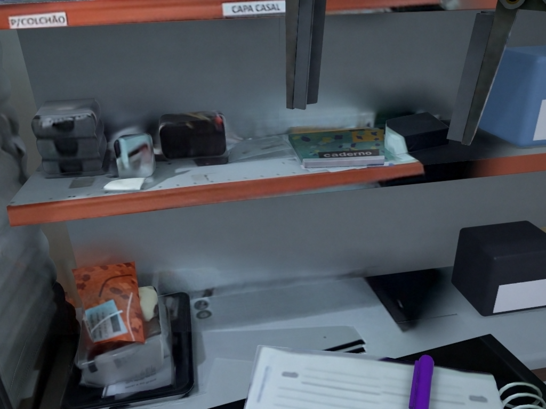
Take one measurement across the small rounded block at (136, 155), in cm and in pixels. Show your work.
Physical size: about 8.0 cm
Opposite edges: (115, 159), (154, 153)
Apparent size = sqrt((154 - 115)^2 + (159 - 153)^2) = 39 px
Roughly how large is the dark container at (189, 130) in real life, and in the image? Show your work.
Physical size: about 15.2 cm
Opposite edges: (159, 137), (226, 132)
Apparent size = sqrt((226 - 159)^2 + (137 - 132)^2) = 67 px
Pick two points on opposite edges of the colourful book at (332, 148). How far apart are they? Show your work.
Physical size: about 20.9 cm
Opposite edges: (294, 150), (384, 146)
Apparent size = sqrt((384 - 294)^2 + (150 - 146)^2) = 90 px
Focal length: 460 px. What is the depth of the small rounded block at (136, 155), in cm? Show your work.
Depth = focal length * physical size / apparent size = 460 * 8.0 / 39 = 94.4 cm
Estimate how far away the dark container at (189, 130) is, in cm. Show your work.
Depth = focal length * physical size / apparent size = 460 * 15.2 / 67 = 104.4 cm
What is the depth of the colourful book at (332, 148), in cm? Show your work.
Depth = focal length * physical size / apparent size = 460 * 20.9 / 90 = 106.8 cm
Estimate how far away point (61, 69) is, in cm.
105.9
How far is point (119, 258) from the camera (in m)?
1.315
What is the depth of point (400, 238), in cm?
148.4
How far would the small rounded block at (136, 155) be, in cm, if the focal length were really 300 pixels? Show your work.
Depth = focal length * physical size / apparent size = 300 * 8.0 / 39 = 61.5 cm
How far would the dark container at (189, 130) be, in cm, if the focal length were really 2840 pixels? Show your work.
Depth = focal length * physical size / apparent size = 2840 * 15.2 / 67 = 644.3 cm
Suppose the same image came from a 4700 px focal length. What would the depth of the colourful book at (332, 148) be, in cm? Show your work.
Depth = focal length * physical size / apparent size = 4700 * 20.9 / 90 = 1091.4 cm
